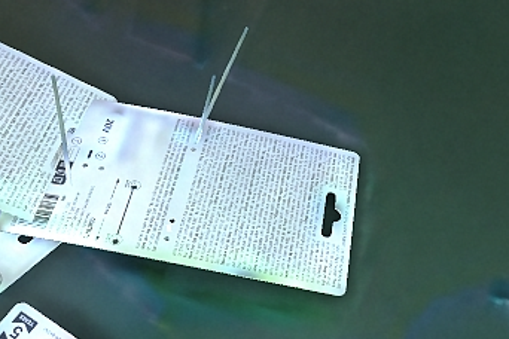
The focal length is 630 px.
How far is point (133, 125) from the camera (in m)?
0.359
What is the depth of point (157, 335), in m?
0.313
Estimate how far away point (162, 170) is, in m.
0.345
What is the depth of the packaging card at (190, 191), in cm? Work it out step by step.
Physical size ≈ 16.6 cm
Opposite edges: (50, 165), (352, 222)
Size in pixels = √((352 - 50)² + (222 - 165)²) = 307 px
Distance from the camera = focal length · physical size / size in pixels = 630 · 16.6 / 307 = 34.1 cm
